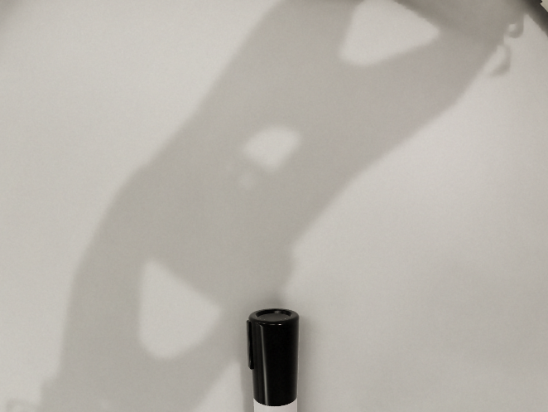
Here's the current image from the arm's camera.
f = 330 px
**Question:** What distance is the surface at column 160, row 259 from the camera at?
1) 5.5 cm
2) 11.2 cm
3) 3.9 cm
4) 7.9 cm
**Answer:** 2

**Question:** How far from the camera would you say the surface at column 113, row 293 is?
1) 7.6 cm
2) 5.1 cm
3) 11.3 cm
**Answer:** 3

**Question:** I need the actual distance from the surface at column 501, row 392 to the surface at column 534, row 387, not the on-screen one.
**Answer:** 2.2 cm.

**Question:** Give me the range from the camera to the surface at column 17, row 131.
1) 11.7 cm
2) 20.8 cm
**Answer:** 1

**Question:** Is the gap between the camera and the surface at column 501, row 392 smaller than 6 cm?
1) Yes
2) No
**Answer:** 2

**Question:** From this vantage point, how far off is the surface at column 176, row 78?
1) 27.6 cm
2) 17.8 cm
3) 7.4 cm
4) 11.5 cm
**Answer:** 4

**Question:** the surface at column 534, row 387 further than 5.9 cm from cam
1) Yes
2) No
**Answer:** 1

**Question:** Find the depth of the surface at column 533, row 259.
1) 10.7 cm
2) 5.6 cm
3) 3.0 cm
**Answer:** 1

